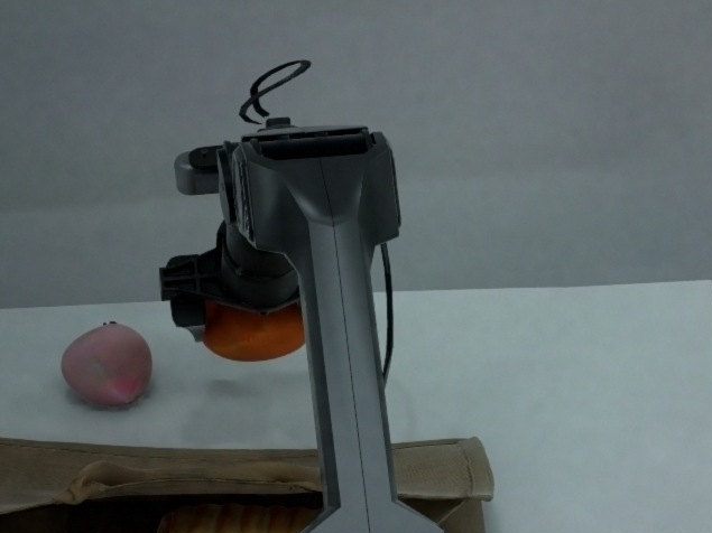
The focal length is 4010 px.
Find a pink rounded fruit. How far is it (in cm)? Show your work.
Location: (120, 354)
Edges: (74, 391), (146, 343)
Apparent span = √((146 - 74)² + (391 - 343)²) = 87 px
Physical span ≈ 6.5 cm
Distance from the camera = focal length × physical span / apparent span = 4010 × 6.5 / 87 = 299.6 cm
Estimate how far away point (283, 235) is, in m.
2.449
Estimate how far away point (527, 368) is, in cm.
304.6
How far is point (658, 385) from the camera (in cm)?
302.7
